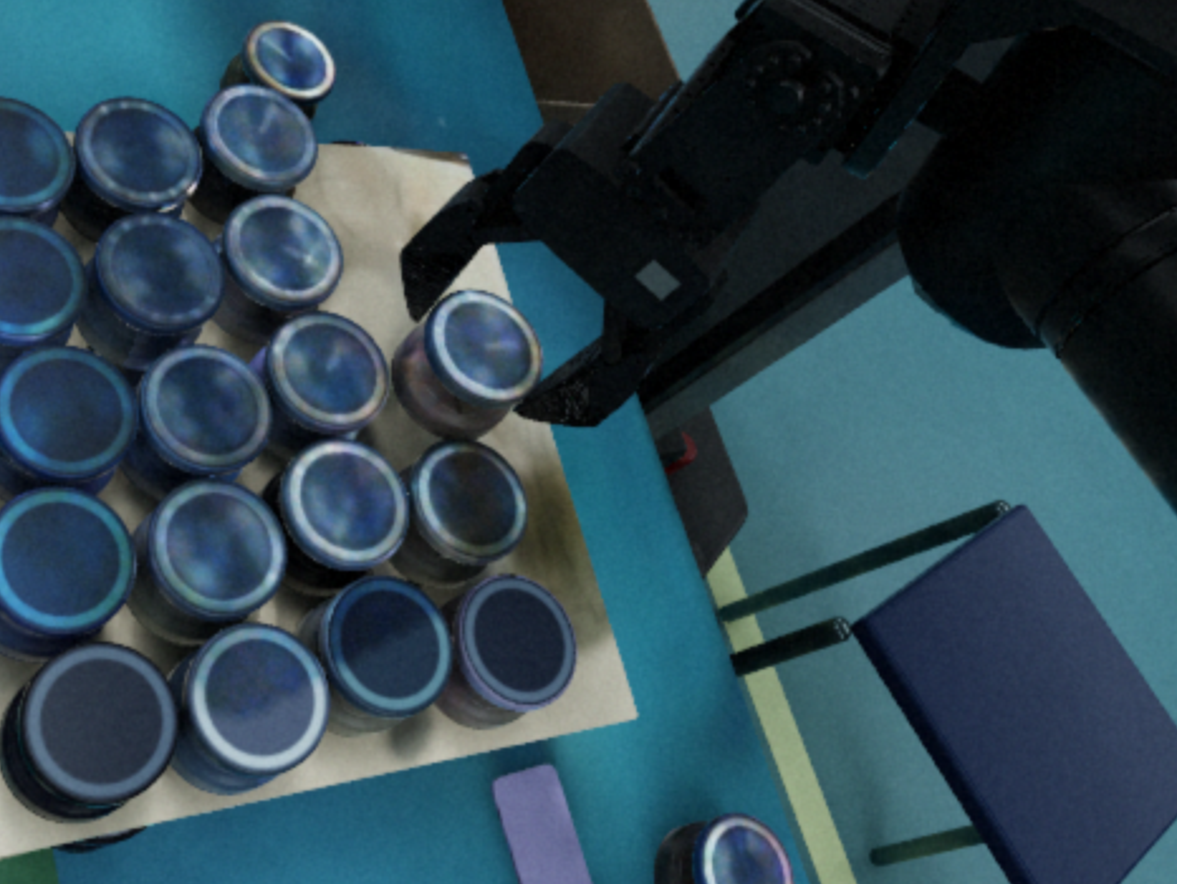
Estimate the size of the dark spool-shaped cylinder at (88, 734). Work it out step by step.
True size ≈ 7.2 cm
Edge pixels: (20, 802), (156, 667)
Size in the image = √((156 - 20)² + (802 - 667)²) = 192 px
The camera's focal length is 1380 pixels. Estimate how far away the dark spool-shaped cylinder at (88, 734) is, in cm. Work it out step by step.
Depth = focal length × true size / size in the image = 1380 × 7.2 / 192 = 51.8 cm
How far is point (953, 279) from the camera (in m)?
0.453
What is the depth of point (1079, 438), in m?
2.205
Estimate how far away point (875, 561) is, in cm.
150.1
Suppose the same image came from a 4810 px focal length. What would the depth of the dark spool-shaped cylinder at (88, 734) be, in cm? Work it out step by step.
Depth = focal length × true size / size in the image = 4810 × 7.2 / 192 = 180.4 cm
